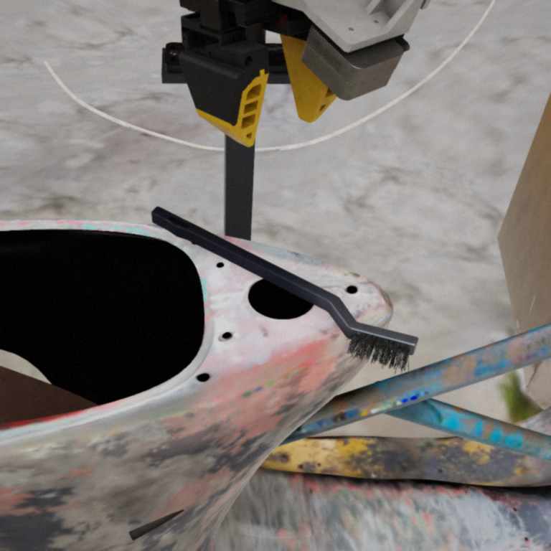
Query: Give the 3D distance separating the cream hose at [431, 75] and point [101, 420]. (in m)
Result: 1.527 metres
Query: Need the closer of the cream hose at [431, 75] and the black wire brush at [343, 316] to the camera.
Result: The black wire brush
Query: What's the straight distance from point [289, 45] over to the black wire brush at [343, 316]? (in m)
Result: 0.196 metres
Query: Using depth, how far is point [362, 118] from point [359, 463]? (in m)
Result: 0.861 metres
